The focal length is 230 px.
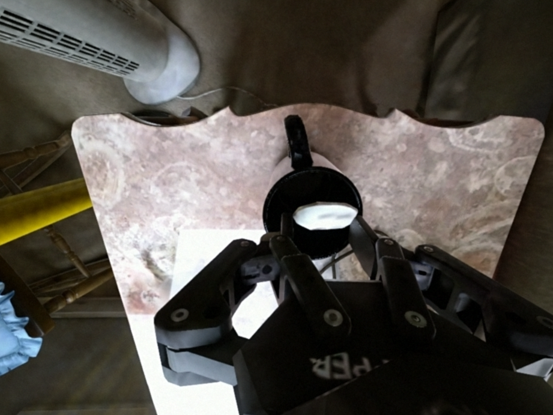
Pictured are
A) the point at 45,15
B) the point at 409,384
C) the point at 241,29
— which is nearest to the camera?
the point at 409,384

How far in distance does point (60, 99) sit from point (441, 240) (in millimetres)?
1089

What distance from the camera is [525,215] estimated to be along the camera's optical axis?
0.292m

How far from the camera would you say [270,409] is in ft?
0.175

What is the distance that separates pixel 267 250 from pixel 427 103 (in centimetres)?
84.0

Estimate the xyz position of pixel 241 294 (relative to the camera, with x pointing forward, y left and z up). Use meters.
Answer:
(0.117, 0.017, -0.043)

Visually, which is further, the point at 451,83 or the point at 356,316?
the point at 451,83

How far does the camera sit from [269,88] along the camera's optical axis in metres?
0.740

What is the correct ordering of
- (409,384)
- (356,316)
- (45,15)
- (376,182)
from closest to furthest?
(409,384) → (356,316) → (376,182) → (45,15)

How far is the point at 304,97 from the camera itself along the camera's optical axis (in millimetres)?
745

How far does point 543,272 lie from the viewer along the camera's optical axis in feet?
0.866

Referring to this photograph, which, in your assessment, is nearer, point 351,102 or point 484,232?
point 484,232

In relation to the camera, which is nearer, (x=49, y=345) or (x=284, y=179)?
(x=284, y=179)

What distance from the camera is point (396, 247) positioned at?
118mm

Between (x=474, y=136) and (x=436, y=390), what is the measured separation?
12.43 inches

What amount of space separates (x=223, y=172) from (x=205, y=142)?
0.039 meters

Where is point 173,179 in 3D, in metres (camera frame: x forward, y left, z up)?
(0.281, 0.120, 0.033)

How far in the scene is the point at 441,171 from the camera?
0.881 ft

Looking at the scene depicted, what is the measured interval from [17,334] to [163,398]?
357 mm

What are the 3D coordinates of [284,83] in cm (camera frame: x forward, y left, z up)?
(73.3, -2.7, 39.2)

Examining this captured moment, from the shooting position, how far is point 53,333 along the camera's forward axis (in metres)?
0.887

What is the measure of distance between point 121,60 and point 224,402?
70.9 cm

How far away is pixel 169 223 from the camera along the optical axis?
0.302 meters
